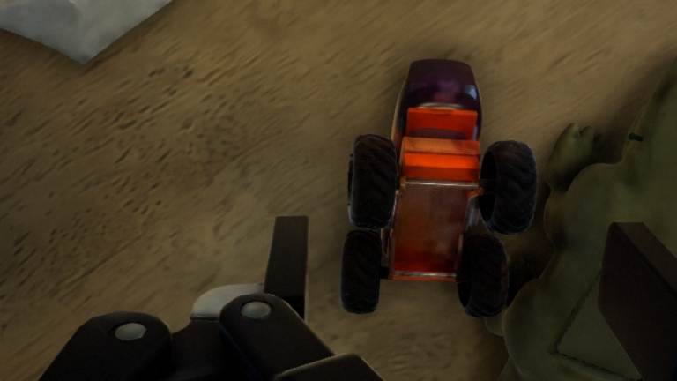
(1) Estimate the camera's range to point 513,264. Measure in m.
Solution: 0.279
(2) Farther one, point 433,61 or point 33,336?
Solution: point 33,336
(3) How far back from the lens is point 439,114, in m?
Solution: 0.228
